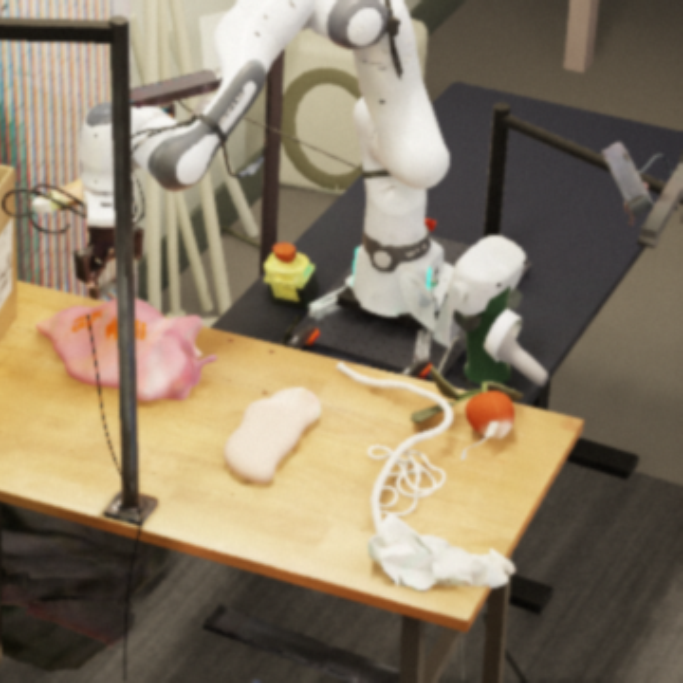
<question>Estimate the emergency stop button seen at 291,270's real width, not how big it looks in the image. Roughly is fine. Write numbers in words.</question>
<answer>ten centimetres</answer>
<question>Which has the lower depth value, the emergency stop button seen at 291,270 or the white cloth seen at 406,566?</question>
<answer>the white cloth</answer>
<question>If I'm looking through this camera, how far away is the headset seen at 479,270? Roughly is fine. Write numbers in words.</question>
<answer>four hundred forty-six centimetres</answer>
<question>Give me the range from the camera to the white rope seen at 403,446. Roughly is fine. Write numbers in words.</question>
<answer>four hundred thirteen centimetres</answer>
